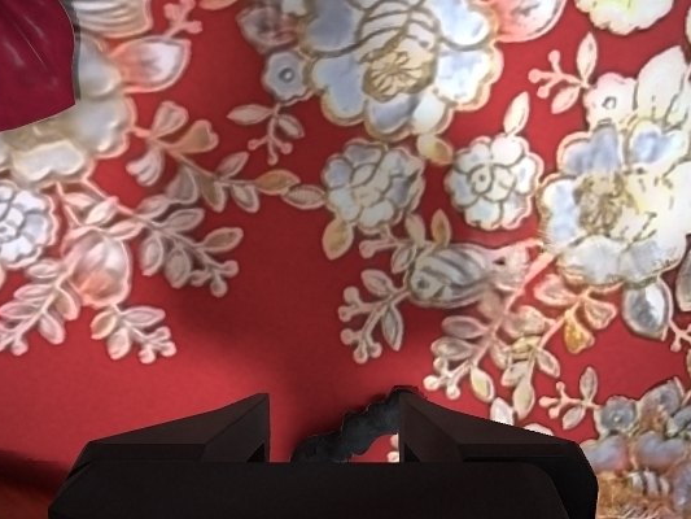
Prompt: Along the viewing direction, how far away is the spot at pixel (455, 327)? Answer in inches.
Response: It's about 10.4 inches away.

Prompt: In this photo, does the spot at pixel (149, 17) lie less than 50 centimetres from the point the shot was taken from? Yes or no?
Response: yes

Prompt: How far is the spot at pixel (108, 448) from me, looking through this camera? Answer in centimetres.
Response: About 11.8 centimetres from the camera.

